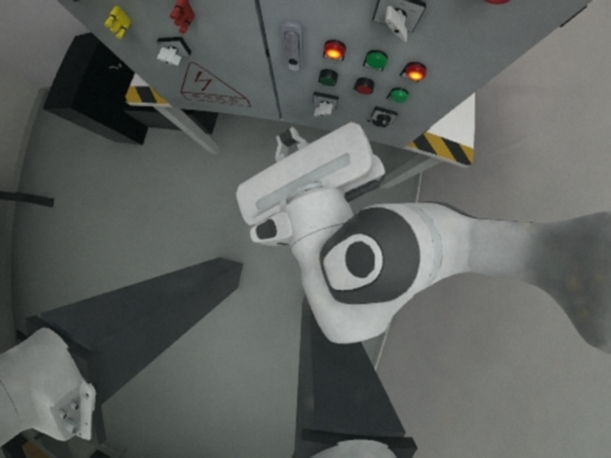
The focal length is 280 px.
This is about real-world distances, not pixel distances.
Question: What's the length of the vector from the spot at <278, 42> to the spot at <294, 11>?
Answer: 0.08 m

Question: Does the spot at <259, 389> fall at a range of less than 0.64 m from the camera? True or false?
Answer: False

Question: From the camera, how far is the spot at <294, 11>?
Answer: 0.27 m

